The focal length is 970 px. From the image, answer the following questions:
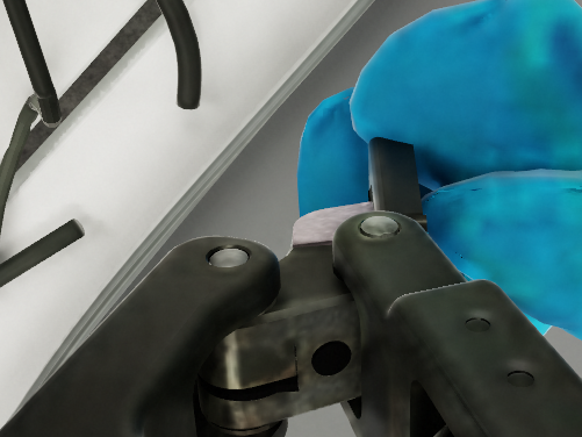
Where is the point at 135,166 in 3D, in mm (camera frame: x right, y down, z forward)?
(-43, -14, 272)

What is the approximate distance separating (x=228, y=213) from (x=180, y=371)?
0.177m

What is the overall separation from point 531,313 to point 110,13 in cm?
14.8

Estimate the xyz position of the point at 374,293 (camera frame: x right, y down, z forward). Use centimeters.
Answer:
(0.9, 0.8, 10.9)

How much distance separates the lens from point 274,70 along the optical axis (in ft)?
0.842

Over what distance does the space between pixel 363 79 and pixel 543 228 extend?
0.040 meters

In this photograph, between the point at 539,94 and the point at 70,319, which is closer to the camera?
the point at 539,94

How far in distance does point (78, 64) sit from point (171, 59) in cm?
2.4

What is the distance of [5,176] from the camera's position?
0.271 meters

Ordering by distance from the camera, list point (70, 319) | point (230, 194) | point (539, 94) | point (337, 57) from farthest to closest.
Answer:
point (70, 319)
point (230, 194)
point (337, 57)
point (539, 94)

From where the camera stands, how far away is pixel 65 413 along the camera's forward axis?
9.2 centimetres

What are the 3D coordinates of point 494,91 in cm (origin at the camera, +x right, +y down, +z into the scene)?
(3.0, -1.9, 14.2)

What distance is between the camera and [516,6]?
0.146 meters

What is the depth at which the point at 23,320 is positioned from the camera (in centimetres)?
29.9

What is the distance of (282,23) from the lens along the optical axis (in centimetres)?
25.0

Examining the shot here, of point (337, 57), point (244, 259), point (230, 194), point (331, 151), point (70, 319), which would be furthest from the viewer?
point (70, 319)

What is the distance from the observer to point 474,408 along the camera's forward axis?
84 millimetres

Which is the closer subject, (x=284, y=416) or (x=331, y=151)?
(x=284, y=416)

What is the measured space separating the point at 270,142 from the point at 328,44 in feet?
0.143

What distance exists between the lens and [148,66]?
0.841 ft

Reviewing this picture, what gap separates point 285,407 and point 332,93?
14.6cm

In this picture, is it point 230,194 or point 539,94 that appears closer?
point 539,94

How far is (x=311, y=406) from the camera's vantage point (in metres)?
0.124
